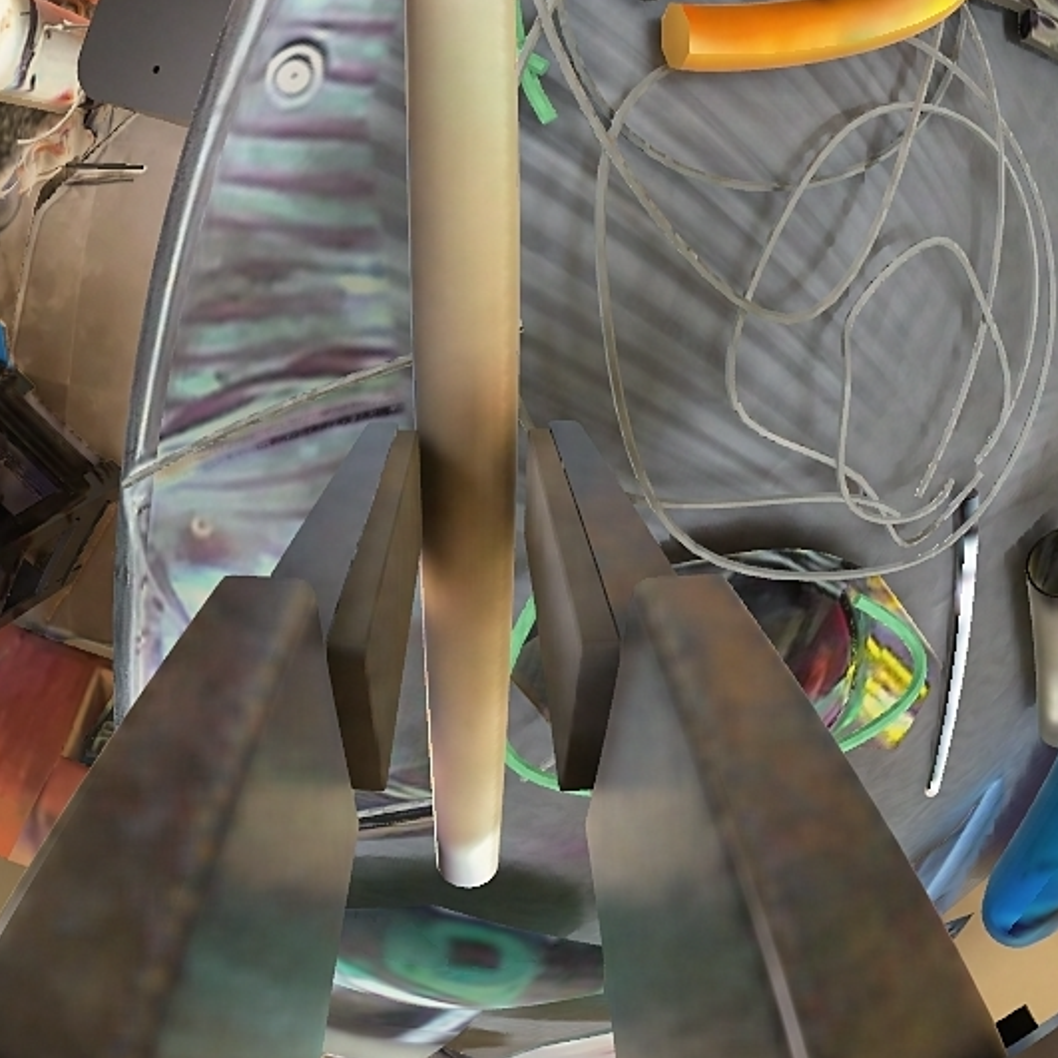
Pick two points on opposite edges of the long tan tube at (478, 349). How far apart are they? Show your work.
Real size: about 1.4 cm
Edge pixels: (412, 351), (519, 349)
Size in the image = sqrt((519 - 412)^2 + (351 - 349)^2) = 107 px
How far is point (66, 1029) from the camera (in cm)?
1.1
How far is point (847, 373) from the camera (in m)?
0.130
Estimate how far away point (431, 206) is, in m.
0.072
